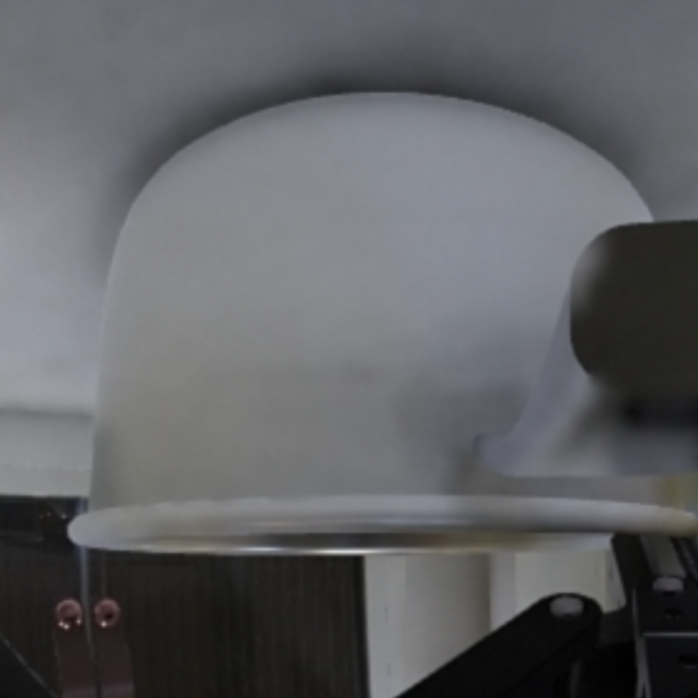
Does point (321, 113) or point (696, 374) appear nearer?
point (696, 374)

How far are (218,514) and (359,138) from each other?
0.209 feet

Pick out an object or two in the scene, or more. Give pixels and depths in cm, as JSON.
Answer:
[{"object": "steel saucepan", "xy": [419, 396], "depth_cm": 10.2}]

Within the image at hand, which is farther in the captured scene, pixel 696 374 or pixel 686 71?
pixel 686 71

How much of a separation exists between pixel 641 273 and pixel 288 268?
0.305 feet

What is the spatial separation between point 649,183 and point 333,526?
0.368ft

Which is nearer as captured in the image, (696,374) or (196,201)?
(696,374)

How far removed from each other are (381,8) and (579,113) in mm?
47

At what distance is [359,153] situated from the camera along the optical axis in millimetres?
114

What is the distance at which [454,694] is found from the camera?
8.9cm

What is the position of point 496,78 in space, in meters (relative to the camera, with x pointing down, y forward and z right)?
(-0.051, 0.123, 0.024)

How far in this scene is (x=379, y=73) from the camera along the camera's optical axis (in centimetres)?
12.4

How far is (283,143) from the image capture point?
0.391 ft

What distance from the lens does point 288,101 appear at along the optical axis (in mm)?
133

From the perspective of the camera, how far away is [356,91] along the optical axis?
0.129 meters

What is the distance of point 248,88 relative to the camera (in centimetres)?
12.8

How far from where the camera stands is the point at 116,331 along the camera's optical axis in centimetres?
13.2

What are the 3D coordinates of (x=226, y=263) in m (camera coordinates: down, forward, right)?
(-0.014, 0.115, -0.020)
